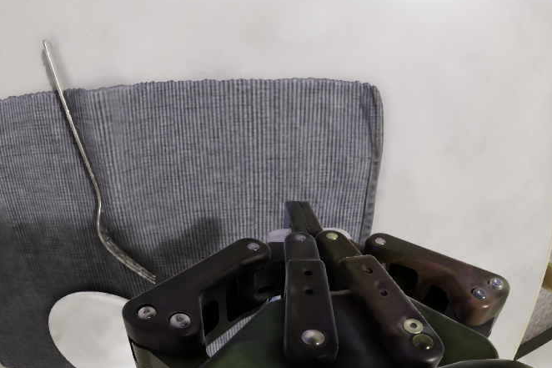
The left/right gap between the gripper fingers and the fork measures 13.1 cm left.
The arm's lateral step to align the jaws with the point at 2,287 is 27.4 cm left.
With the gripper as reference, the point at 33,141 sits to the left.
The fork lies ahead of the gripper tips, along the gripper axis, by 5.8 cm.
Relative to where the gripper currently aims, the point at 17,299 lies 25.7 cm left and 13.4 cm down.
